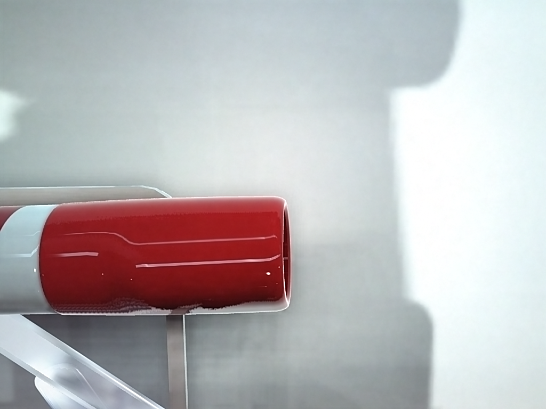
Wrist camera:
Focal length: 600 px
[INFO] d(point (210, 341), the red marker at pixel (115, 275)): 0.047 metres
[INFO] Euclidean point (170, 273)–point (447, 371): 0.068 metres
[INFO] sensor-to-red marker at pixel (115, 275) distance: 0.073 metres
[INFO] point (311, 195) z distance from camera: 0.111 metres
